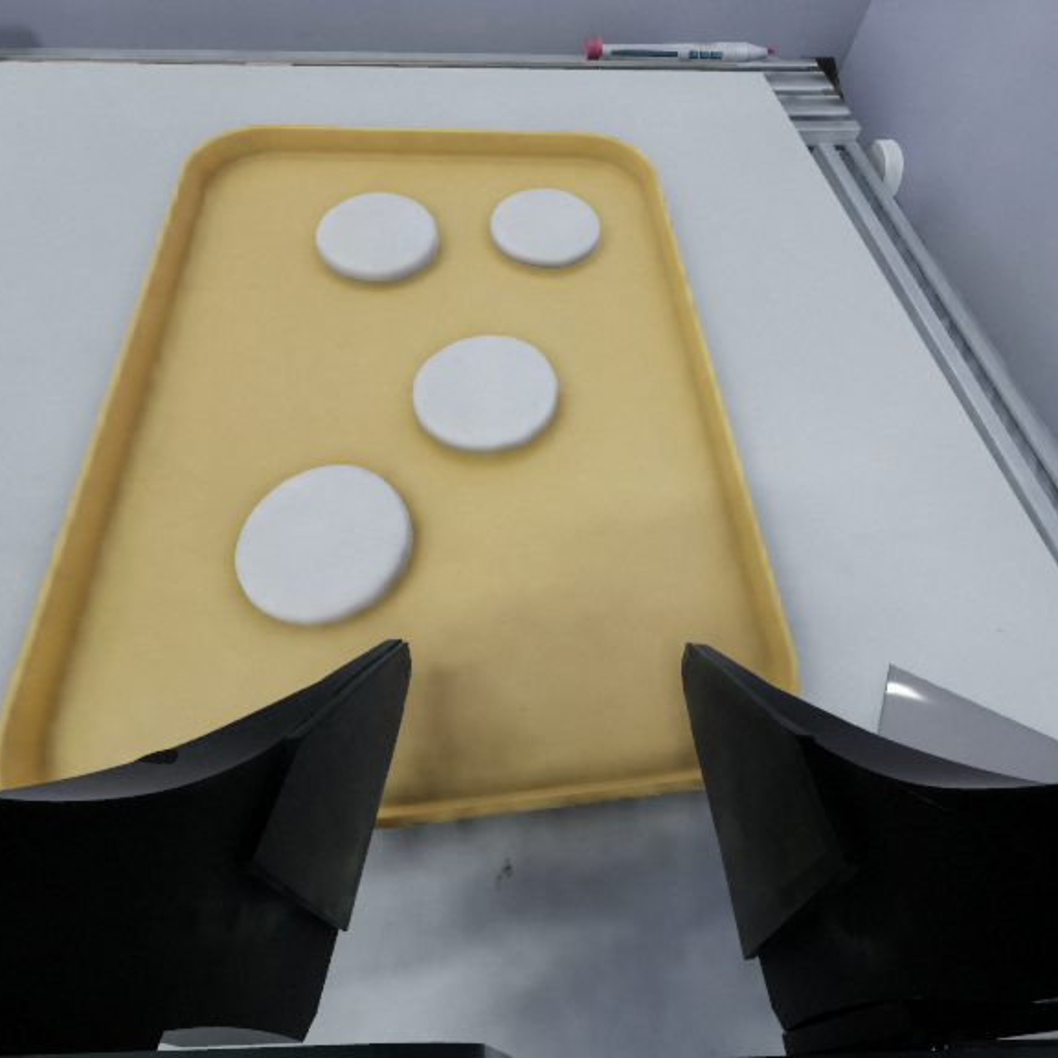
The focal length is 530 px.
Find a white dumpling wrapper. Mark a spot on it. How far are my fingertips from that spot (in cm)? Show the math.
Where the fingertips would meet: pixel (546, 642), depth ≈ 14.2 cm
White dumpling wrapper: pixel (309, 555), depth ≈ 17.1 cm
Forward = object depth - fingertip depth = 17.1 - 14.2 = 2.9 cm
Right of the fingertips ≈ -7.8 cm
Down from the fingertips ≈ -2.1 cm
Straight-line distance = sqrt(forward^2 + right^2 + down^2) = sqrt(2.9^2 + (-7.8)^2 + (-2.1)^2) = 8.6 cm
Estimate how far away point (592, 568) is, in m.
0.186
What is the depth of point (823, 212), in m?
0.295
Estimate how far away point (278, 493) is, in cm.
18.0
